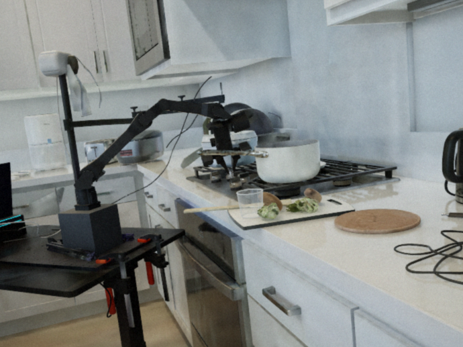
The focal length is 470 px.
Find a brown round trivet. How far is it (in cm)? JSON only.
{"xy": [355, 222], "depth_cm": 104.5}
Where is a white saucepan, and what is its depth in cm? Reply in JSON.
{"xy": [298, 154], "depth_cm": 136.2}
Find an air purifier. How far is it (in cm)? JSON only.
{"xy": [47, 137], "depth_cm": 303.5}
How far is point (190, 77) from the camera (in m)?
2.878
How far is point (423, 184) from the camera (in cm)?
140.1
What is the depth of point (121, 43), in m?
3.099
